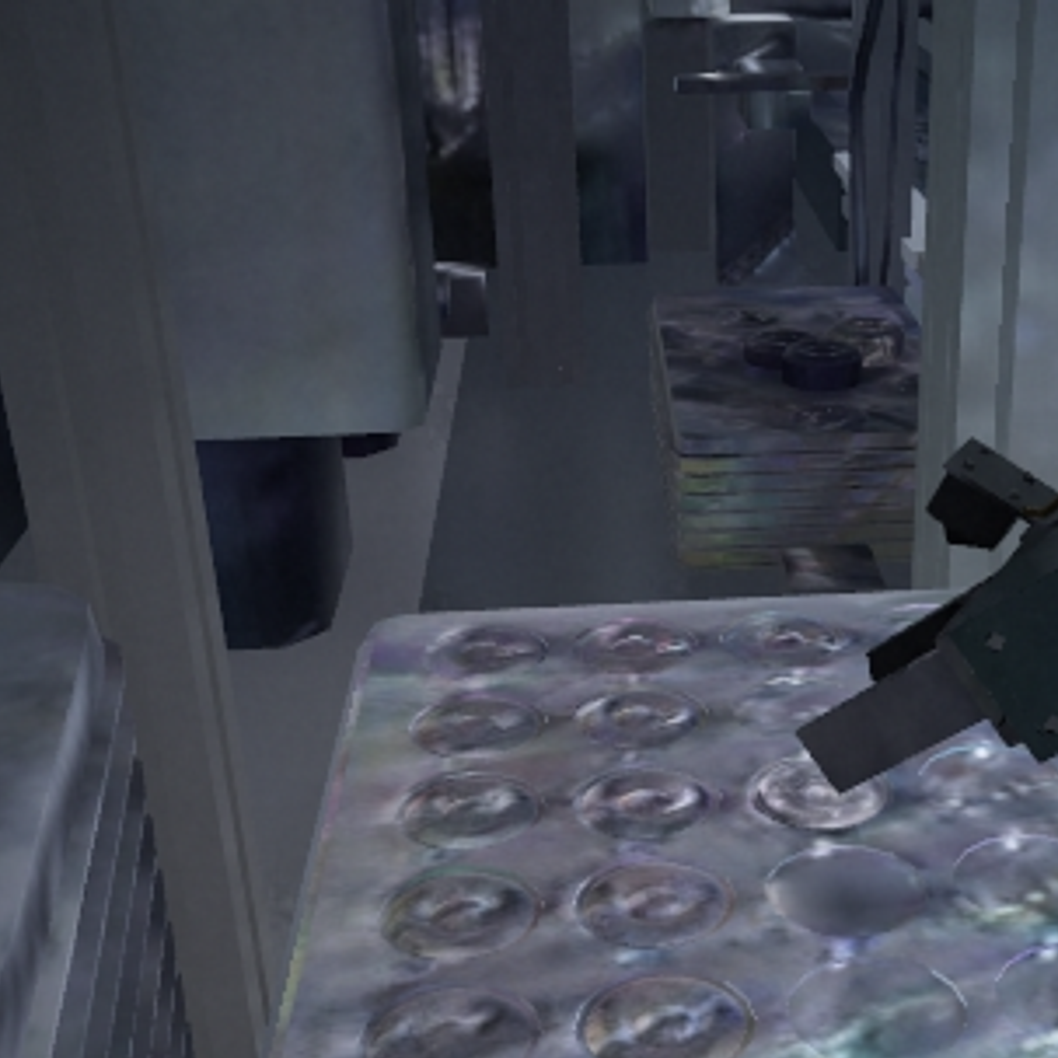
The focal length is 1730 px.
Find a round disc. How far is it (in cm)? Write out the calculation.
Position in the image: (602, 804)
Edges: (579, 803), (711, 803)
Apparent size = 711 - 579 = 132 px
True size: about 4.5 cm
Depth = focal length * true size / apparent size = 1730 * 4.5 / 132 = 59.0 cm
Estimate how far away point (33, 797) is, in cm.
30.1
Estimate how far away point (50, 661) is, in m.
0.348
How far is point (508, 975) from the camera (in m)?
0.504
